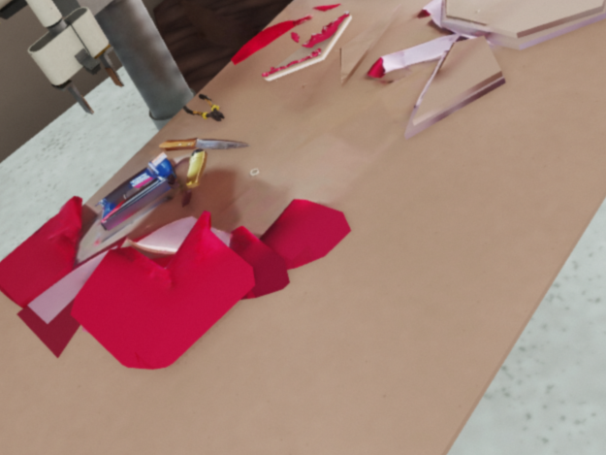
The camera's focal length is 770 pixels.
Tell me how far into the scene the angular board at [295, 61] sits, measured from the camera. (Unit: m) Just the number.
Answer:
2.12
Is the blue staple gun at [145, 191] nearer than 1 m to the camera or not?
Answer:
no
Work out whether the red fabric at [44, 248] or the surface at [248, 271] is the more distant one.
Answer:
red fabric at [44, 248]
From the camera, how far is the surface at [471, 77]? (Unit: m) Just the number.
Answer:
1.79
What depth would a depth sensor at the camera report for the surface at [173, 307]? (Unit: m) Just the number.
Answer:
1.57
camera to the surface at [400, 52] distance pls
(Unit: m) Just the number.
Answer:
2.02
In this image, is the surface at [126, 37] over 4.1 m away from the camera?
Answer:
no
